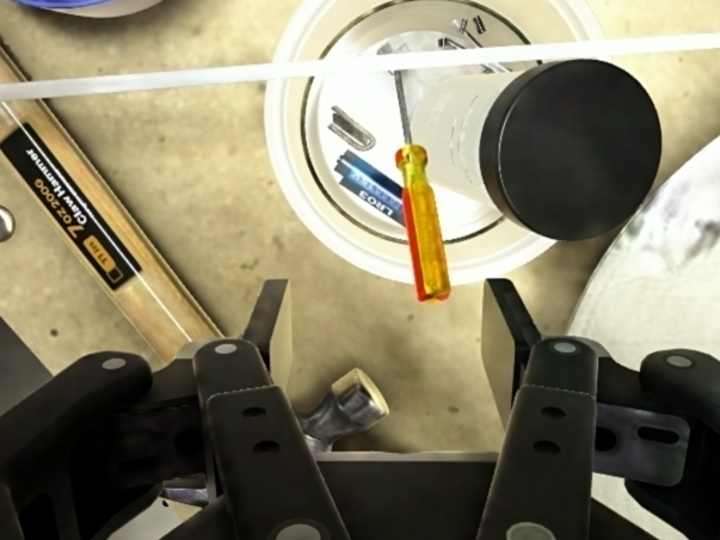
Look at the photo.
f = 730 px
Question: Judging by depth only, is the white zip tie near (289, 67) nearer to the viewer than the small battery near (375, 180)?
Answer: Yes.

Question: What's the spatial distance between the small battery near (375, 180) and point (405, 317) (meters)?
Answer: 0.064

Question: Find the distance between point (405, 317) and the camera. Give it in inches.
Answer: 12.7

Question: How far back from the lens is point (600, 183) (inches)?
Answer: 8.1

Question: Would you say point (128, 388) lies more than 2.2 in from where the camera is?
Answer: Yes.

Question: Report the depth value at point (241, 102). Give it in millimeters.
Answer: 306

